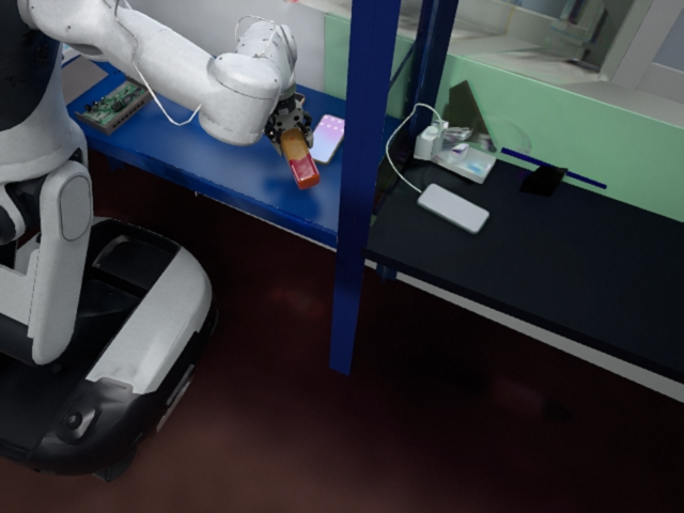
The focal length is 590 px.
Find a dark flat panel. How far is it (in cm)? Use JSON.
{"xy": [468, 111], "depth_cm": 140.0}
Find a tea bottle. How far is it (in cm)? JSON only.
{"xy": [306, 175], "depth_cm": 128.5}
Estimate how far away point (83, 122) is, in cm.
146.3
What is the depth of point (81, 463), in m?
1.462
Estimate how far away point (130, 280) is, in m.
1.811
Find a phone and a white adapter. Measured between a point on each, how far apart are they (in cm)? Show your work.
Phone: at (428, 200), depth ≈ 136.3 cm
White adapter: at (423, 143), depth ≈ 136.1 cm
Gap across the image ≈ 13.2 cm
Depth gap = 136.3 − 136.1 = 0.2 cm
Straight-line distance = √(gap across the image² + depth gap²) = √(13.2² + 0.2²) = 13.2 cm
